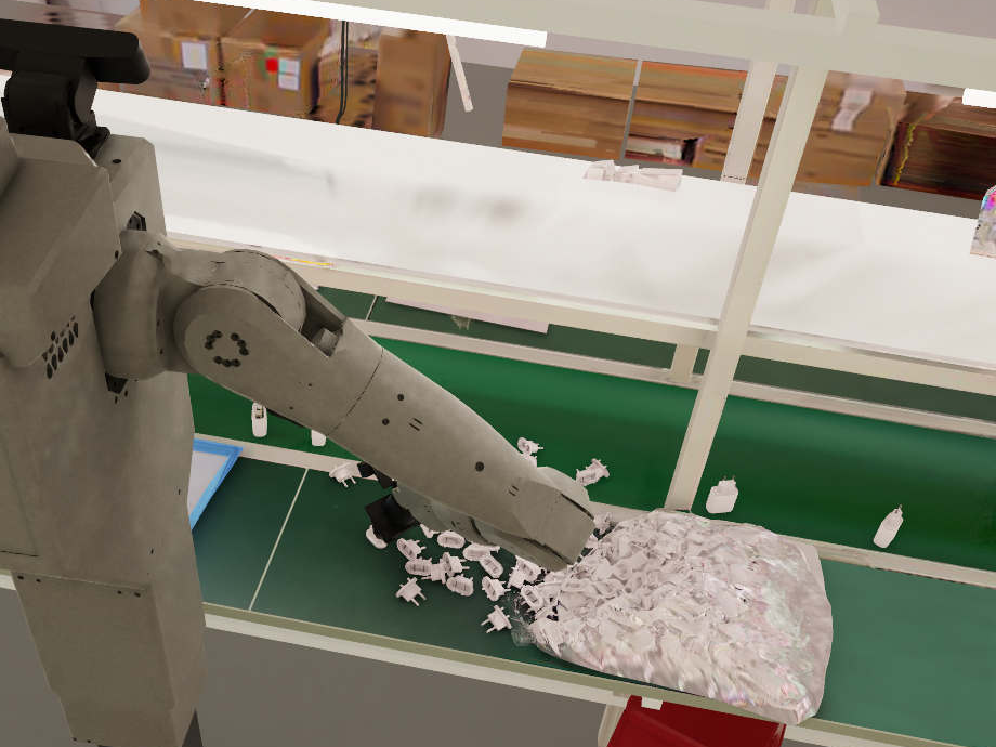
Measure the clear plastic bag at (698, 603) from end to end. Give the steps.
True size ≈ 42.3 cm
Edge pixels: (573, 569), (832, 641)
Apparent size = √((832 − 573)² + (641 − 569)²) = 269 px
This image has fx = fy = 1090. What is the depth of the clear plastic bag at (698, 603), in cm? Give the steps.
Distance from the camera = focal length × true size / apparent size = 1090 × 42.3 / 269 = 171.4 cm
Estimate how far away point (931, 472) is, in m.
2.15
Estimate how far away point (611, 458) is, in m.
2.12
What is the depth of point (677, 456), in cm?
213.5
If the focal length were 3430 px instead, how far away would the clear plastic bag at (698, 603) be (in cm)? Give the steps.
Distance from the camera = focal length × true size / apparent size = 3430 × 42.3 / 269 = 539.4 cm
